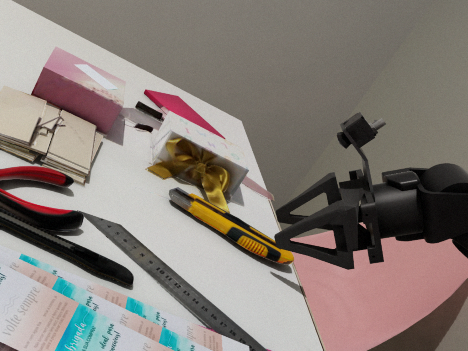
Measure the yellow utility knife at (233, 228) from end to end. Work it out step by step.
Physical span ≈ 15.2 cm
Endpoints: (170, 189), (290, 263)
Apparent span = √((290 - 170)² + (263 - 189)²) = 141 px
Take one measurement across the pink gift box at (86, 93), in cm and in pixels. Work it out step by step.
Physical span ≈ 9.1 cm
Endpoints: (42, 69), (119, 112)
Apparent span = √((119 - 42)² + (112 - 69)²) = 88 px
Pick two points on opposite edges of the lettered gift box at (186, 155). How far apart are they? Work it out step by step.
Physical span ≈ 12.1 cm
Endpoints: (154, 138), (240, 183)
Apparent span = √((240 - 154)² + (183 - 138)²) = 97 px
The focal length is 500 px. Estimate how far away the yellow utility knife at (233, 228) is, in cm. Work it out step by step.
Distance = focal length × physical span / apparent span = 500 × 15.2 / 141 = 53.9 cm
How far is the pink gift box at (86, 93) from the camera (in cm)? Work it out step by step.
Distance = focal length × physical span / apparent span = 500 × 9.1 / 88 = 51.7 cm
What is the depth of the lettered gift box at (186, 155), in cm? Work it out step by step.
Distance = focal length × physical span / apparent span = 500 × 12.1 / 97 = 62.4 cm
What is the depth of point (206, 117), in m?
0.857
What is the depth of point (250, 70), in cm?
190.5
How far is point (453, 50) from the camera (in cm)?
163.5
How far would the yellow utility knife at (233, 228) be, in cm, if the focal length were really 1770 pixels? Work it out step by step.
Distance = focal length × physical span / apparent span = 1770 × 15.2 / 141 = 190.8 cm
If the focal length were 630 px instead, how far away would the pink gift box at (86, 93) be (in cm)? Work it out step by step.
Distance = focal length × physical span / apparent span = 630 × 9.1 / 88 = 65.1 cm
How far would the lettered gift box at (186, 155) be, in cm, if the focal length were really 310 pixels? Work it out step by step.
Distance = focal length × physical span / apparent span = 310 × 12.1 / 97 = 38.7 cm
